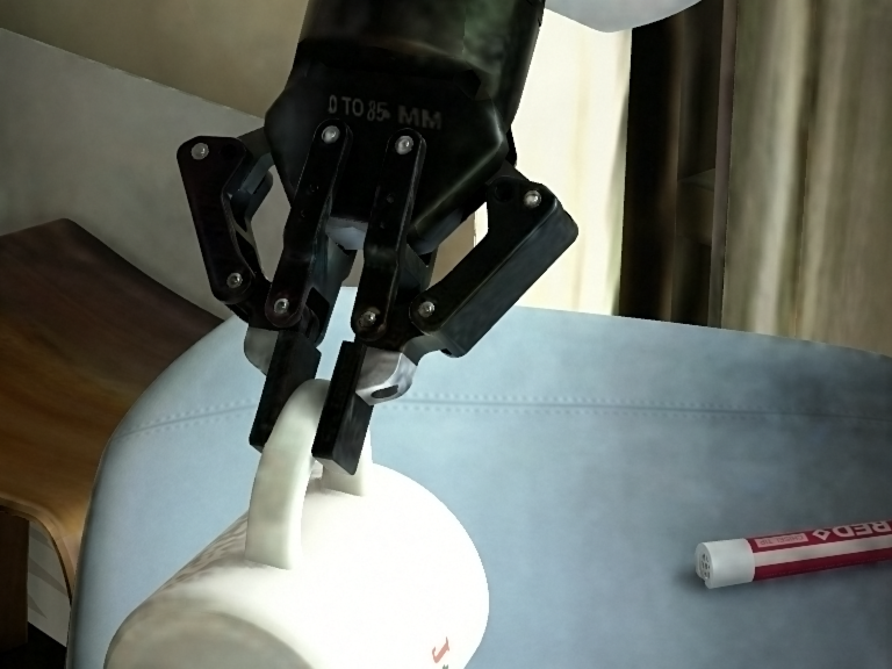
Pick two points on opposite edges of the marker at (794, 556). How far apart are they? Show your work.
Real span ≈ 1.7 cm
Opposite edges: (791, 532), (797, 574)
Span in the image = √((797 - 791)² + (574 - 532)²) = 42 px
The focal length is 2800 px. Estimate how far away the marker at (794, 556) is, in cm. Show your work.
Distance from the camera = focal length × real span / span in the image = 2800 × 1.7 / 42 = 113.3 cm
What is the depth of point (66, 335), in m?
1.905
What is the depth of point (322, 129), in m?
0.892
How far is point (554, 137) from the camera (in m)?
1.762
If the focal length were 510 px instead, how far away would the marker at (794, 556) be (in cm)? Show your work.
Distance from the camera = focal length × real span / span in the image = 510 × 1.7 / 42 = 20.6 cm
